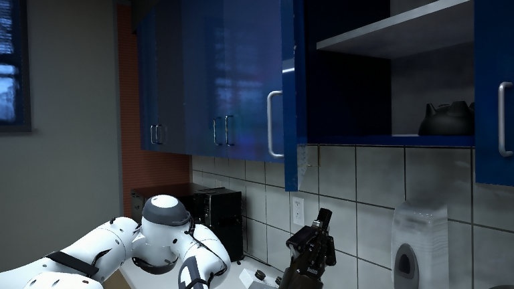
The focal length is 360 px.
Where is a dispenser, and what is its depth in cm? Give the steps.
Location: (410, 281)
Opposite edges: (394, 266), (418, 266)
Span in pixels = 418 - 394 = 24 px
Physical span ≈ 7.1 cm
Distance = focal length * physical span / span in pixels = 360 * 7.1 / 24 = 106.5 cm
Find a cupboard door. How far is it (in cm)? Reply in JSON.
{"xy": [293, 98], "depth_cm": 52.9}
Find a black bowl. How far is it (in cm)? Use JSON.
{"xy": [446, 124], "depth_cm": 67.0}
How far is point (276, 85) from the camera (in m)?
1.066
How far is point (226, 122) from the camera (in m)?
1.285
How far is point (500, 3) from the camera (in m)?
0.549
